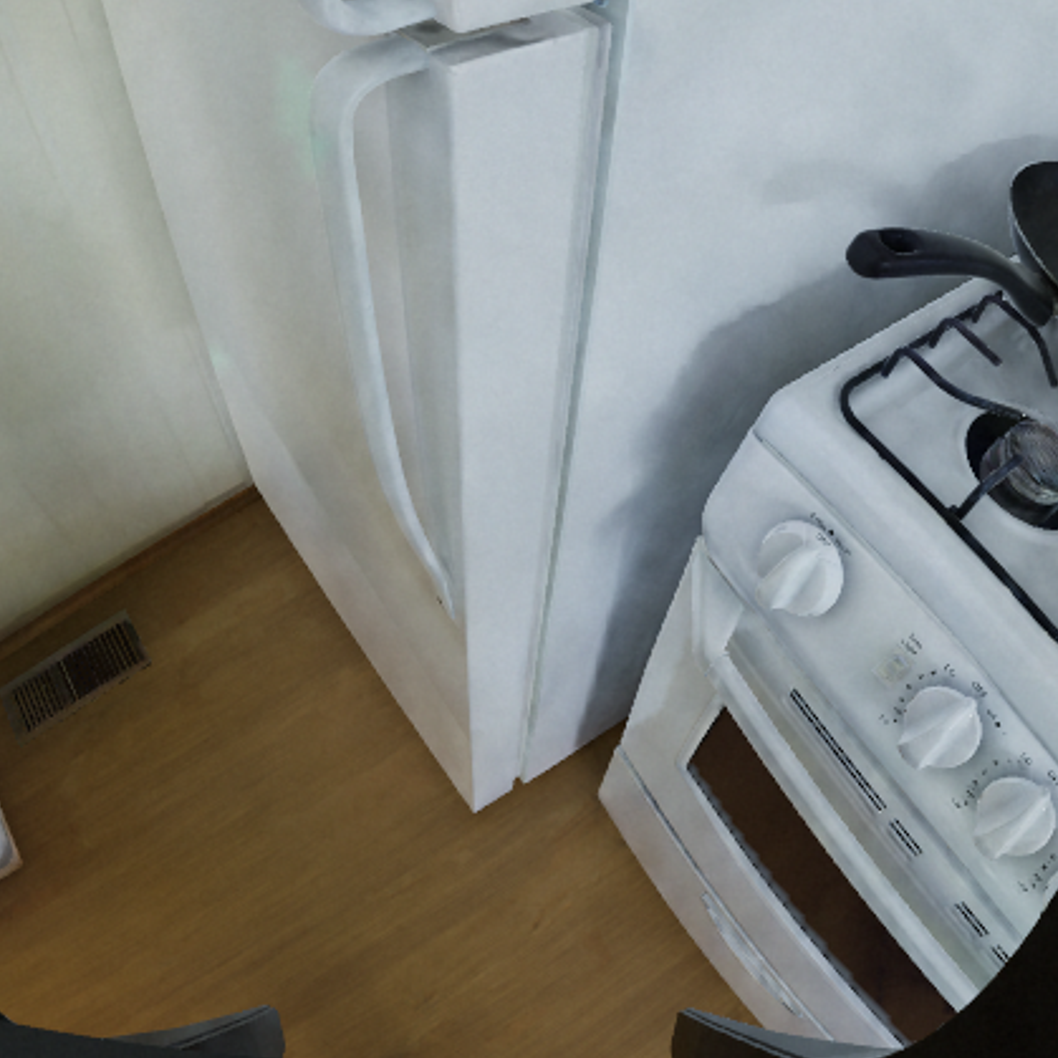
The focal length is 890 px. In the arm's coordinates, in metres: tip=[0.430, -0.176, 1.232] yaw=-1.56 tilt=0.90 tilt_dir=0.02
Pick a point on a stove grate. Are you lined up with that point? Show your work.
Stove grate: pixel (940, 508)
Where the gripper would land if it went straight down: (487, 1040)
Offset right in the picture ≈ 0.268 m
Offset up in the picture ≈ 0.275 m
Picture right, in the arm's axes = (cos(yaw), sin(yaw)) = (cos(-1.56), sin(-1.56)) = (0.011, -1.000)
Picture up, in the arm's axes = (-sin(yaw), cos(yaw)) = (1.000, 0.011)
Move = offset right · picture right + offset up · picture up = 0.268 · (0.011, -1.000) + 0.275 · (1.000, 0.011) = (0.278, -0.265) m
Target = tip + move = (0.430, -0.176) + (0.278, -0.265) = (0.708, -0.441) m
Length of the move = √(0.278² + (-0.265)²) = 0.384 m
Lined up (within 0.02 m)? 0.384 ≥ 0.02, so no
